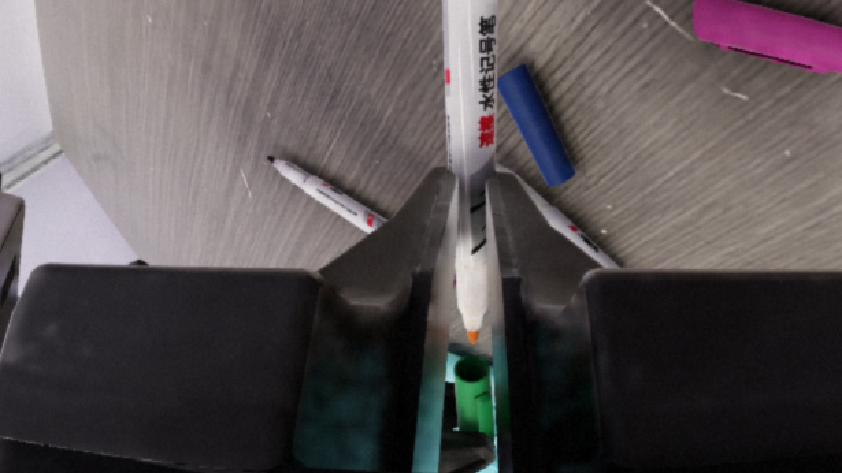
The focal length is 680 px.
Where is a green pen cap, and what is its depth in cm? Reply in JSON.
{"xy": [473, 367], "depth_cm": 20.3}
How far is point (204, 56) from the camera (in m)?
0.361
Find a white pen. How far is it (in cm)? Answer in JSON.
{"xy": [475, 49], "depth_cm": 12.1}
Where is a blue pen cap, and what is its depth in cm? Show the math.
Pixel: (527, 100)
Edge pixels: (509, 71), (564, 181)
Size in pixels = √((564 - 509)² + (181 - 71)²) = 123 px
Physical size ≈ 4.1 cm
Distance = focal length × physical size / size in pixels = 680 × 4.1 / 123 = 22.7 cm
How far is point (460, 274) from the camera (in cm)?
16.3
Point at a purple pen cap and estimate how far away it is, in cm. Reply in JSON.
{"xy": [756, 29], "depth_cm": 14.7}
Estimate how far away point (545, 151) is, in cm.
21.8
